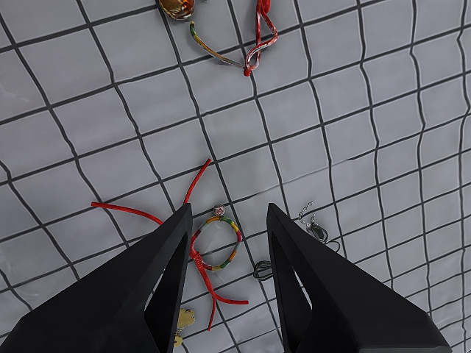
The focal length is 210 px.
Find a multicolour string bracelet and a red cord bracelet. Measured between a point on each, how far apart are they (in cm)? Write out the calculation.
Multicolour string bracelet: at (218, 212), depth ≈ 17.9 cm
Red cord bracelet: at (261, 6), depth ≈ 14.1 cm
Offset across the image ≈ 14.5 cm
Depth offset = 17.9 - 14.1 = 3.8 cm
Total distance = √(offset across the image² + depth offset²) = √(14.5² + 3.8²) = 15.0 cm
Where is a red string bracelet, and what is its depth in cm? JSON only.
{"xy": [223, 299], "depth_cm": 20.2}
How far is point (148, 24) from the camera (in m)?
0.144
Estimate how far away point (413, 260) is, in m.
0.238
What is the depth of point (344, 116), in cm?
17.8
